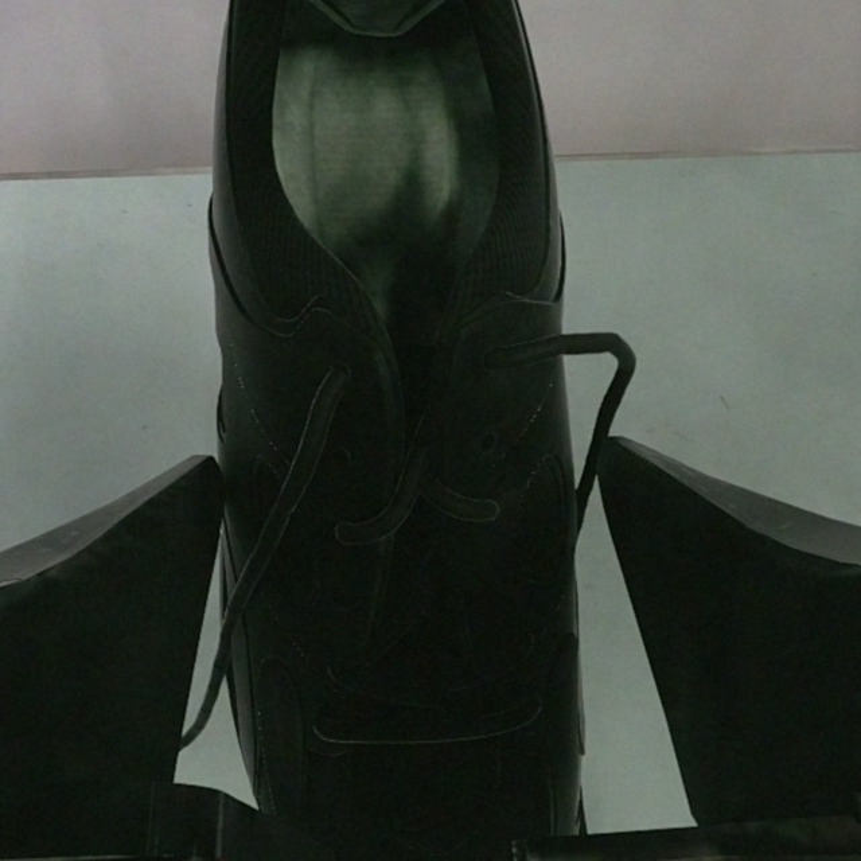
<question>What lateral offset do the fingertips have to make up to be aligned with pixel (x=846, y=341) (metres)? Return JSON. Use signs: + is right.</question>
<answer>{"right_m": 0.275}</answer>
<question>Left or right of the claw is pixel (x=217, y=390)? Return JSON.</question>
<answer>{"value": "left"}</answer>
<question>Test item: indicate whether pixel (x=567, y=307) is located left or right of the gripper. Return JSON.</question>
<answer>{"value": "right"}</answer>
